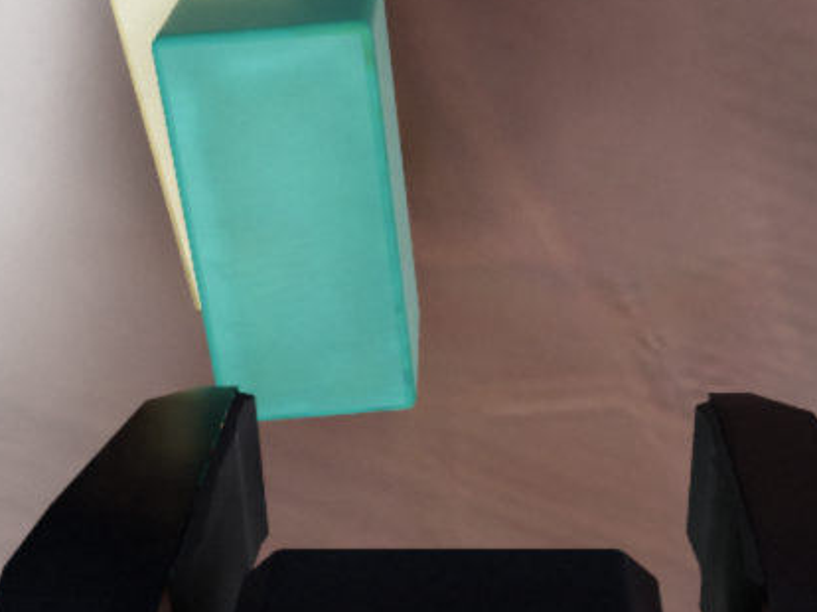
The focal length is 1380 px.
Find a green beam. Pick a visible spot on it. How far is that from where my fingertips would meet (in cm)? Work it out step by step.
Where the fingertips would meet: at (476, 443), depth ≈ 16.5 cm
Green beam: at (334, 202), depth ≈ 19.0 cm
Forward = object depth − fingertip depth = 19.0 − 16.5 = 2.5 cm
Right of the fingertips ≈ -2.0 cm
Down from the fingertips ≈ -2.9 cm
Straight-line distance = √(forward² + right² + down²) = √(2.5² + (-2.0)² + (-2.9)²) = 4.3 cm
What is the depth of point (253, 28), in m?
0.180
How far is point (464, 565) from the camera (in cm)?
9.1
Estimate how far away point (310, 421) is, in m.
0.273
